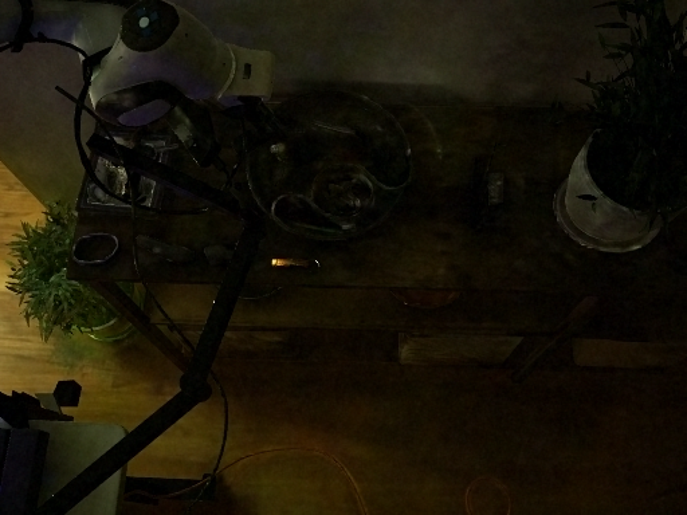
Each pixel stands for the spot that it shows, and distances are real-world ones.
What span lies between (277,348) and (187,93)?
2.819 feet

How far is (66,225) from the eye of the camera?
5.072 feet

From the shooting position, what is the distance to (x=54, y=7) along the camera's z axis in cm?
84.5

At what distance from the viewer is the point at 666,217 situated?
822mm

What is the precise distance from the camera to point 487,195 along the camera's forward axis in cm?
114.7

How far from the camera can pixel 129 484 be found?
1.424m

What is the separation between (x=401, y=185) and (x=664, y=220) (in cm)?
42.1

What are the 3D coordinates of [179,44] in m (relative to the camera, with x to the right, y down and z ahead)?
(-0.193, -0.250, 0.808)

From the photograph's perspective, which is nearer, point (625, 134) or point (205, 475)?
point (625, 134)

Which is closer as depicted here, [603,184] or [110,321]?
[603,184]

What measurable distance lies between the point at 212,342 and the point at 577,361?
1275 mm

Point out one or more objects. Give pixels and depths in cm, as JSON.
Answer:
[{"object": "oval tray", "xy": [340, 164], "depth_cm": 113.6}, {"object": "potted plant", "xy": [619, 162], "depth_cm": 91.1}]

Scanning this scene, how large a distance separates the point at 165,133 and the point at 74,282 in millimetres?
467

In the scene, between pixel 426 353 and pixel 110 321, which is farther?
pixel 110 321

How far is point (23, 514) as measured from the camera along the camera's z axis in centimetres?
90.3

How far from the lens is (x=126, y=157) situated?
67.1 centimetres

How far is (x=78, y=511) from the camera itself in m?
0.948

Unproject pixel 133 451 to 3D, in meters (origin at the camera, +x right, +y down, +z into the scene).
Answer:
(-0.188, 0.173, 0.615)
